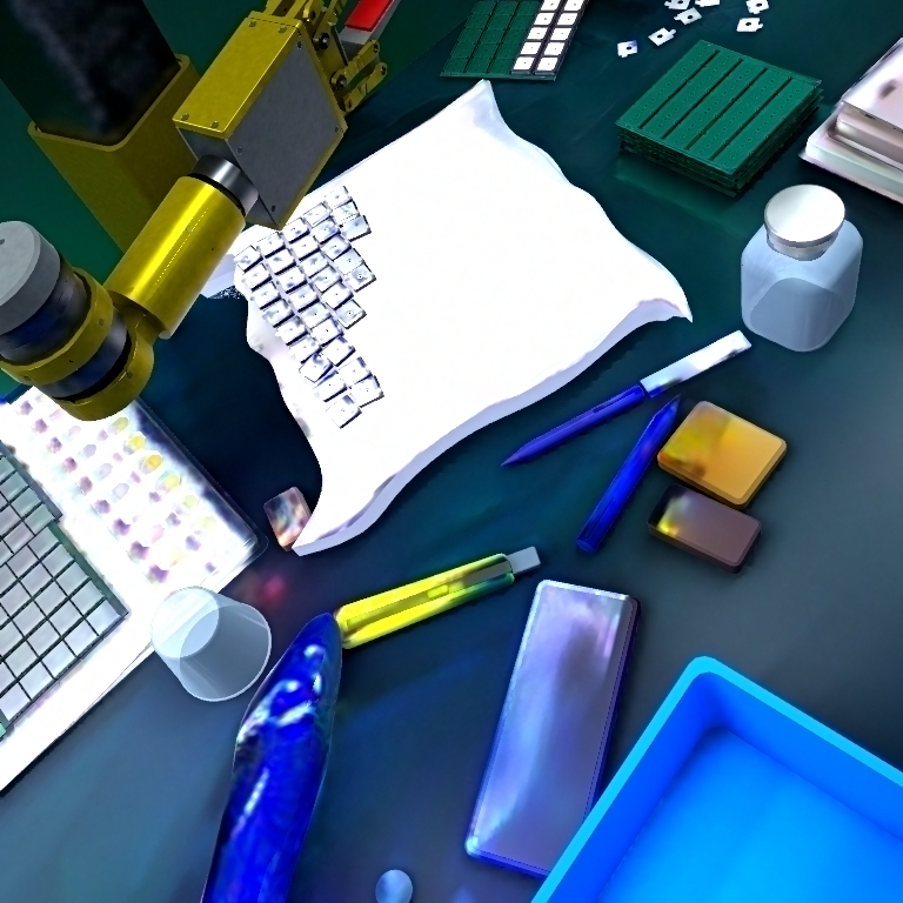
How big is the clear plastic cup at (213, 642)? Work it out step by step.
True size ≈ 8.5 cm
Edge pixels: (168, 596), (253, 682)
Size in pixels = √((253 − 168)² + (682 − 596)²) = 121 px
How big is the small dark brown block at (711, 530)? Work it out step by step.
True size ≈ 6.8 cm
Edge pixels: (657, 504), (752, 550)
Size in pixels = √((752 − 657)² + (550 − 504)²) = 106 px
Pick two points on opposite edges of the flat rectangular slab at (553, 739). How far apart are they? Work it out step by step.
True size ≈ 18.1 cm
Edge pixels: (517, 871), (596, 589)
Size in pixels = √((596 − 517)² + (871 − 589)²) = 293 px
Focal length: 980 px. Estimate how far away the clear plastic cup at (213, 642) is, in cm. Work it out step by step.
Distance from the camera = focal length × true size / size in pixels = 980 × 8.5 / 121 = 68.8 cm
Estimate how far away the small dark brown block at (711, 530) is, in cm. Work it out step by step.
Distance from the camera = focal length × true size / size in pixels = 980 × 6.8 / 106 = 62.9 cm
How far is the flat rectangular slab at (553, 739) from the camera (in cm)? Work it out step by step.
Distance from the camera = focal length × true size / size in pixels = 980 × 18.1 / 293 = 60.5 cm
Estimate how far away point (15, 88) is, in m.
0.97
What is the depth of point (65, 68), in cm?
90.5
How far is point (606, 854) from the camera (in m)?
0.54
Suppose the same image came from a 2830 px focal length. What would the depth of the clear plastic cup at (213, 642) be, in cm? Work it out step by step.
Distance from the camera = focal length × true size / size in pixels = 2830 × 8.5 / 121 = 198.8 cm
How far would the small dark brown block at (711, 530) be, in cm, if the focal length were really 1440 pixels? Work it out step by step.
Distance from the camera = focal length × true size / size in pixels = 1440 × 6.8 / 106 = 92.4 cm
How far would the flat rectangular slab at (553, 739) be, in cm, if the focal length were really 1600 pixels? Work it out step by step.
Distance from the camera = focal length × true size / size in pixels = 1600 × 18.1 / 293 = 98.8 cm
